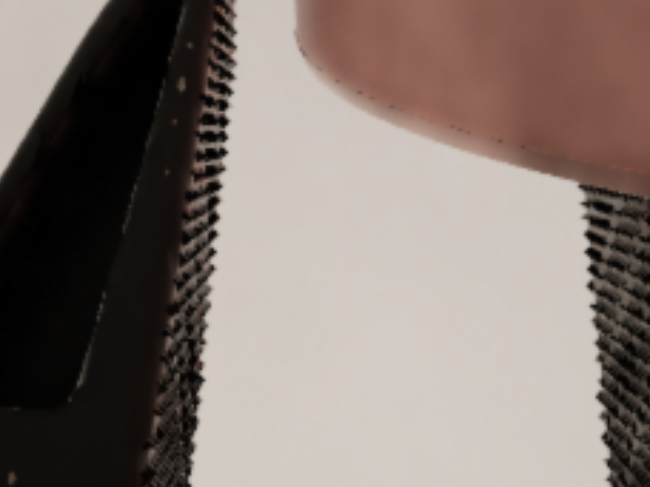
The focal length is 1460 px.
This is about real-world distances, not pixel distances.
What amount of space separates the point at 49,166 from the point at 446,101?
0.029m

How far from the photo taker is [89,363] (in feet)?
0.270

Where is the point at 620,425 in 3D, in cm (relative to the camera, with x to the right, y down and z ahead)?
(2.0, 1.3, 10.1)

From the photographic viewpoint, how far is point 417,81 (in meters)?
0.085

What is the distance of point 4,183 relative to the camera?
9.3 cm

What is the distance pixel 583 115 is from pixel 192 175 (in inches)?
1.23

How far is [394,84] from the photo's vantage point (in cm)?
8.7

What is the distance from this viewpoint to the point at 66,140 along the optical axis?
10.0 cm

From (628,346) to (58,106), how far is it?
41 millimetres

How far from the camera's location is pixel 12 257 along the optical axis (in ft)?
0.308

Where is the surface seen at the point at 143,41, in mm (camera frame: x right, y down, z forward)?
(-14, -15, 111)

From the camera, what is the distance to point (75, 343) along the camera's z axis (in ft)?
0.301

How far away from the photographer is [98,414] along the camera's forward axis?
0.080 m

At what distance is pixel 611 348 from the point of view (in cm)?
10.5

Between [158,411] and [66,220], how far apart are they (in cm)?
2.3

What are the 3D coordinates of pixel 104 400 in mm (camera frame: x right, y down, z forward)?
(-12, 8, 80)
